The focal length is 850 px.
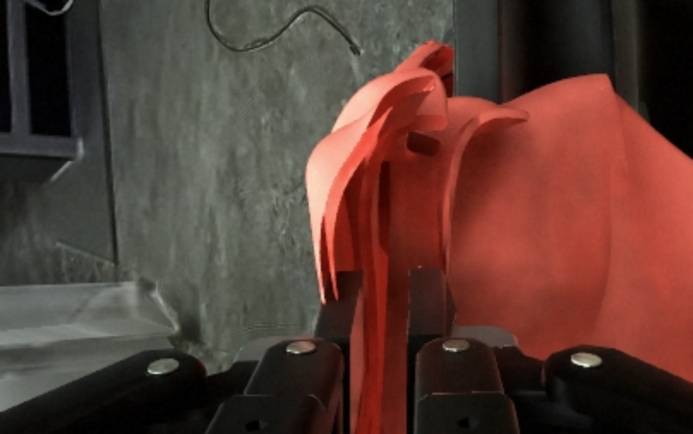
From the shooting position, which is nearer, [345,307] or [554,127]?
[345,307]

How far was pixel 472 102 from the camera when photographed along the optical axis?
0.202 m

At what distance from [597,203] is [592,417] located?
0.113m

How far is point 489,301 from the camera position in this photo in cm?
18.8

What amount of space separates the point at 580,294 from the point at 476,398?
11.5 centimetres

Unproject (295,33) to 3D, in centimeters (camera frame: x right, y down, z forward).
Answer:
(-12.3, -45.2, 208.5)

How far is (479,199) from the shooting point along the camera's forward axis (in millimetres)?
190

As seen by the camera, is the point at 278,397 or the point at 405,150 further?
the point at 405,150

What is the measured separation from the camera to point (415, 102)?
0.152m

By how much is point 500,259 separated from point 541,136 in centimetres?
3.7

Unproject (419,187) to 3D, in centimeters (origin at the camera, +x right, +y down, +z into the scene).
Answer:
(1.6, -0.6, 18.7)

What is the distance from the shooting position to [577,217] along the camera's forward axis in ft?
0.677

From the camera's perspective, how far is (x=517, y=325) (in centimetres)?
19.3

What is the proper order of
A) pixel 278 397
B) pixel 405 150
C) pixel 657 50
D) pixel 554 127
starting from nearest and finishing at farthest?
pixel 278 397, pixel 405 150, pixel 554 127, pixel 657 50

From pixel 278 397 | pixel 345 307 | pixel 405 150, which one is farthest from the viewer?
pixel 405 150

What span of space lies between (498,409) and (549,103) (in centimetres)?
13.3

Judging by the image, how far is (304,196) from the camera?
6.683 ft

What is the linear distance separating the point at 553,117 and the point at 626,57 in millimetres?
267

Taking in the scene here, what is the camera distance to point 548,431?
116mm

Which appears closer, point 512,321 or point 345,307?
point 345,307

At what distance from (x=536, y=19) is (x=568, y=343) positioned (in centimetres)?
10.0

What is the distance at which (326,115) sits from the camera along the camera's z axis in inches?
77.56

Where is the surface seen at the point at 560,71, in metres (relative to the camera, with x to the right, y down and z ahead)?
(0.065, -0.044, 0.251)
